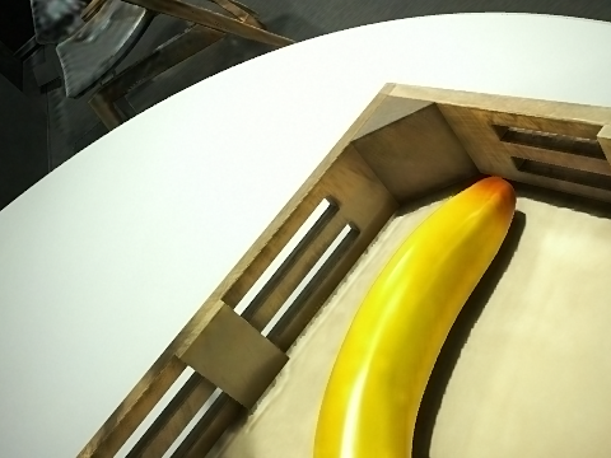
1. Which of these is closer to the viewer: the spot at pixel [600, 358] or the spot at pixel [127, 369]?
Comparing the spot at pixel [600, 358] with the spot at pixel [127, 369], the nearer to the camera is the spot at pixel [600, 358].
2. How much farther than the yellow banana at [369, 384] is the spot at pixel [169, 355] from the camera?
The camera's distance to the spot at pixel [169, 355] is greater than its distance to the yellow banana at [369, 384] by 6 centimeters.
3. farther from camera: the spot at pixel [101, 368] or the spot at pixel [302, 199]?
Between the spot at pixel [101, 368] and the spot at pixel [302, 199], the greater distance from the camera belongs to the spot at pixel [101, 368].
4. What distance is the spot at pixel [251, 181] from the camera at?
The spot at pixel [251, 181] is at a depth of 47 centimeters.
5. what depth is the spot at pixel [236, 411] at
From the lens, the spot at pixel [236, 411] is about 33 centimeters away.
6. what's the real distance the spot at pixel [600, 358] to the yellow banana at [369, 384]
The estimated distance from the yellow banana at [369, 384] to the spot at pixel [600, 358] is 8 centimeters.
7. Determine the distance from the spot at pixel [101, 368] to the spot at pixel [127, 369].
The estimated distance from the spot at pixel [127, 369] to the spot at pixel [101, 368] is 3 centimeters.
